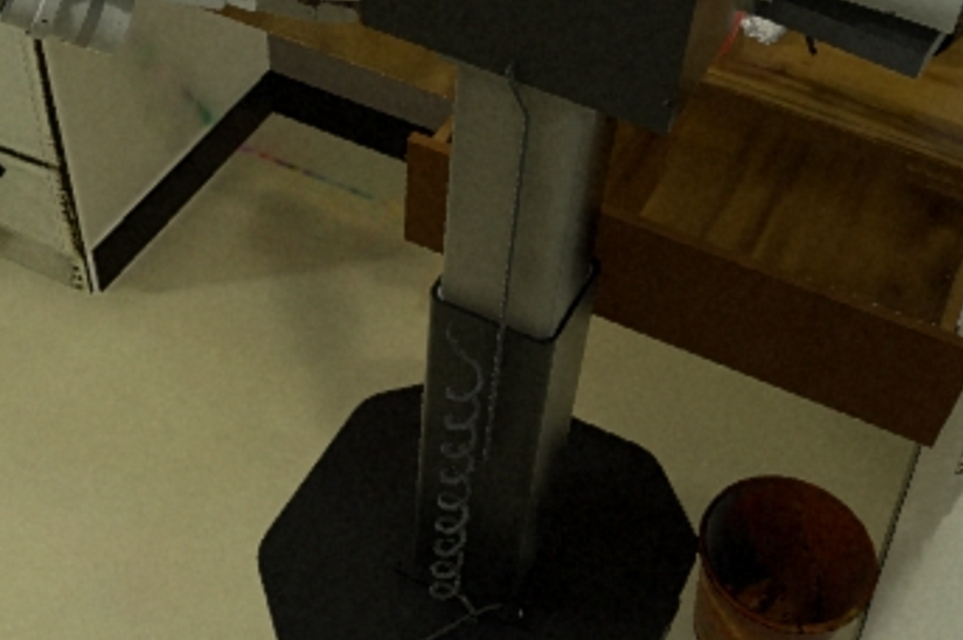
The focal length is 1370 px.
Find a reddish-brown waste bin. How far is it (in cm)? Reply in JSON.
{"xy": [779, 607], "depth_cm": 207.6}
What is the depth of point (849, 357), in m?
1.403
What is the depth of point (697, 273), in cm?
141.9
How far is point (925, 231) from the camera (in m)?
1.579
